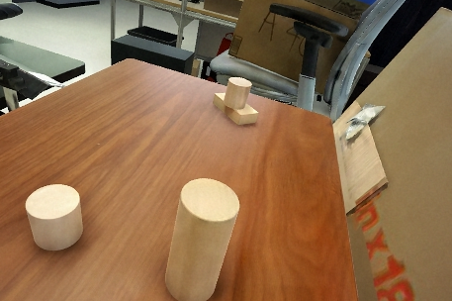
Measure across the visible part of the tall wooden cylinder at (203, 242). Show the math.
Real size ≈ 3.0 cm
Edges: (172, 236), (227, 247)
Apparent size = √((227 − 172)² + (247 − 236)²) = 56 px
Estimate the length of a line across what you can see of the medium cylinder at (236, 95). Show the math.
Real size ≈ 3.8 cm
Edges: (233, 108), (241, 78)
Apparent size = √((241 − 233)² + (108 − 78)²) = 31 px
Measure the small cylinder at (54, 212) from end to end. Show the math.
Real size ≈ 4.0 cm
Edges: (48, 185), (64, 248)
Apparent size = √((64 − 48)² + (248 − 185)²) = 65 px
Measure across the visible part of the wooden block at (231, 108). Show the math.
Real size ≈ 6.4 cm
Edges: (213, 100), (256, 120)
Apparent size = √((256 − 213)² + (120 − 100)²) = 47 px
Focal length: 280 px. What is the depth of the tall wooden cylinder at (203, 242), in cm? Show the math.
Depth = focal length × real size ÷ apparent size = 280 × 3.0 ÷ 56 = 15.0 cm
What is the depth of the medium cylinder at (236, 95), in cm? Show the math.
Depth = focal length × real size ÷ apparent size = 280 × 3.8 ÷ 31 = 34.3 cm
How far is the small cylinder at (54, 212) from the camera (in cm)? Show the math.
Depth = focal length × real size ÷ apparent size = 280 × 4.0 ÷ 65 = 17.2 cm
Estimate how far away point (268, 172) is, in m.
0.280
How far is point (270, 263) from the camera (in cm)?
19.5
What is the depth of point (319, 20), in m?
0.891
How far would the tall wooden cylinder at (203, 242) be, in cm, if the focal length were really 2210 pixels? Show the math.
Depth = focal length × real size ÷ apparent size = 2210 × 3.0 ÷ 56 = 118.4 cm
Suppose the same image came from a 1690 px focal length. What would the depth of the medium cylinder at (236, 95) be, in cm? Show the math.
Depth = focal length × real size ÷ apparent size = 1690 × 3.8 ÷ 31 = 207.2 cm
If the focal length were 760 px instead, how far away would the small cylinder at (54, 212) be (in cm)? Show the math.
Depth = focal length × real size ÷ apparent size = 760 × 4.0 ÷ 65 = 46.8 cm
